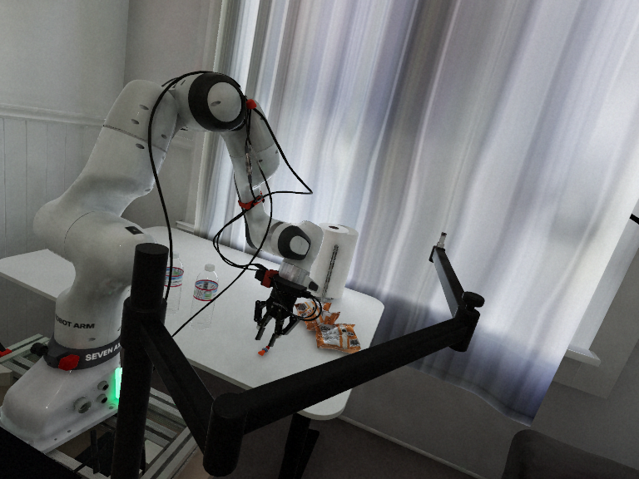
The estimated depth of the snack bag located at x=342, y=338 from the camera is 1112 millimeters.
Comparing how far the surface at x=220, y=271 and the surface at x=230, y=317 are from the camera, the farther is the surface at x=220, y=271.
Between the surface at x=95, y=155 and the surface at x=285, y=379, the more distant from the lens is the surface at x=95, y=155.
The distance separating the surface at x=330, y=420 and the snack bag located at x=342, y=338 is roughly 951 millimeters.
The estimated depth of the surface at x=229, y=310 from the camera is 1183 millimeters.
